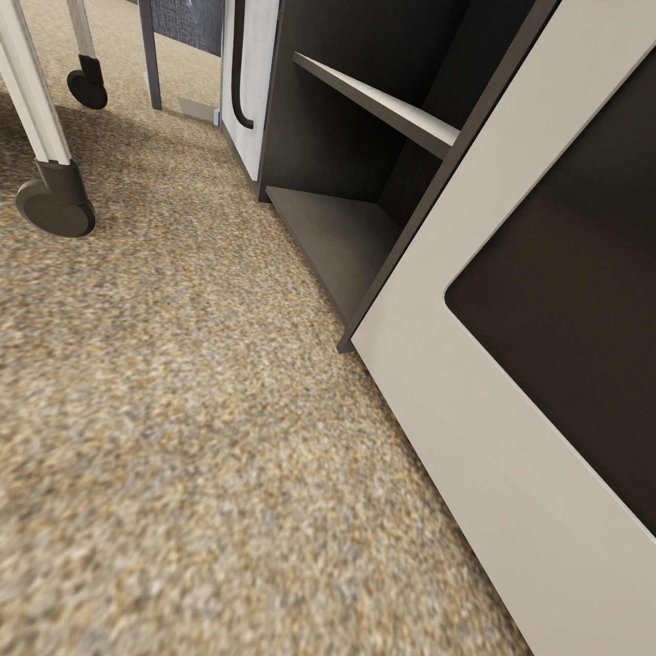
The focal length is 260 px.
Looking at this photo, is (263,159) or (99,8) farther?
(99,8)

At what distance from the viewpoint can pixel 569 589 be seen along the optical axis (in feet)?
0.419

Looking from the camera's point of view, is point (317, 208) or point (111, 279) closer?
point (111, 279)

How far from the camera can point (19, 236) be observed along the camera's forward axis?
25.1cm

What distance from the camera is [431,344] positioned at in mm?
180

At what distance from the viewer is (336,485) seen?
7.79 inches

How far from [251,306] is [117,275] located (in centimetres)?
13.2

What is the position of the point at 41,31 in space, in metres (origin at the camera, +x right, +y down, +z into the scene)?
(-0.764, -0.792, 0.686)

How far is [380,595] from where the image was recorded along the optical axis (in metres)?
0.164

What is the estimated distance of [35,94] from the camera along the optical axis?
0.189 metres

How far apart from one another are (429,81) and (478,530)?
596 millimetres

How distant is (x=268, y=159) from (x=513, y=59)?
37.1 cm

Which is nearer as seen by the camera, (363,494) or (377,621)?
(377,621)

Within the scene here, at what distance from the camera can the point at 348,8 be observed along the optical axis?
0.319m

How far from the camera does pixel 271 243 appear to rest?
385 millimetres

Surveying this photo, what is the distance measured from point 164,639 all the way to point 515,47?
331mm

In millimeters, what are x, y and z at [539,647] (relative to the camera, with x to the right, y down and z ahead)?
(118, 177, 143)
